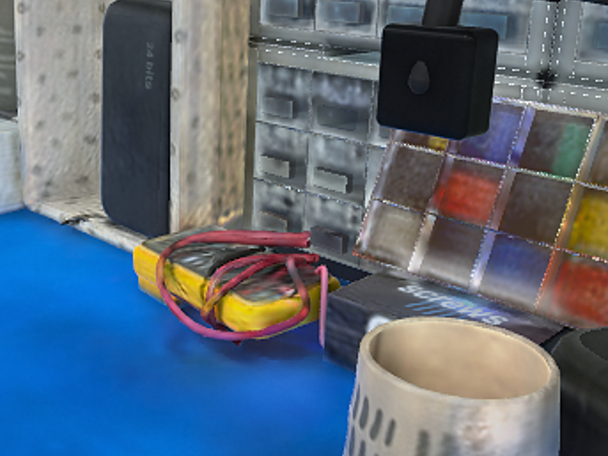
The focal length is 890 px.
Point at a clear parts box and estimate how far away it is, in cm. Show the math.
Location: (520, 212)
Edges: (485, 299), (548, 104)
Span in pixels = sqrt((548 - 485)^2 + (299 - 104)^2) = 205 px
Physical span ≈ 13.3 cm
Depth = focal length * physical span / span in pixels = 890 * 13.3 / 205 = 57.7 cm
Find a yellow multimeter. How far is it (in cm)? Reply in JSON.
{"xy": [259, 313], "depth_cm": 60.5}
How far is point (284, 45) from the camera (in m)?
0.757
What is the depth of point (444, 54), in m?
0.336
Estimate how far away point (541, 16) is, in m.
0.592
